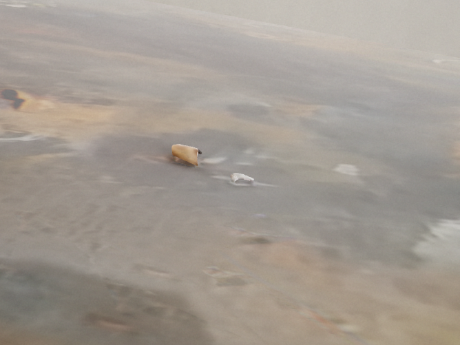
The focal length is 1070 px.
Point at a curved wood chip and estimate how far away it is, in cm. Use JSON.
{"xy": [191, 158], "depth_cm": 38.8}
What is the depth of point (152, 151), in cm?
40.2
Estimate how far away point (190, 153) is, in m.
0.390
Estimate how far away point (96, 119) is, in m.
0.438
